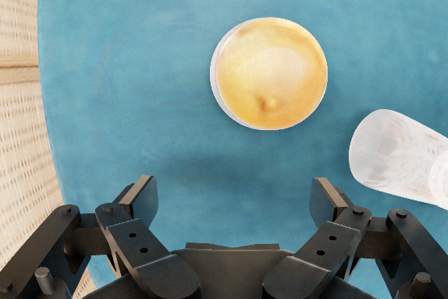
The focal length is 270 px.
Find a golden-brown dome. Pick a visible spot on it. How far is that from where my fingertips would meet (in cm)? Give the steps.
Where the fingertips would meet: pixel (233, 189), depth ≈ 15.0 cm
Golden-brown dome: pixel (293, 74), depth ≈ 15.8 cm
Ahead = object depth − fingertip depth = 15.8 − 15.0 = 0.8 cm
Right of the fingertips ≈ 3.5 cm
Down from the fingertips ≈ -6.6 cm
Total distance = √(ahead² + right² + down²) = √(0.8² + 3.5² + (-6.6)²) = 7.5 cm
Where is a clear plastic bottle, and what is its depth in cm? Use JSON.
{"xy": [404, 166], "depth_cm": 15.7}
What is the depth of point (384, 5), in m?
0.199
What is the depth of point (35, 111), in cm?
48.6
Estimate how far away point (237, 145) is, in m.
0.215
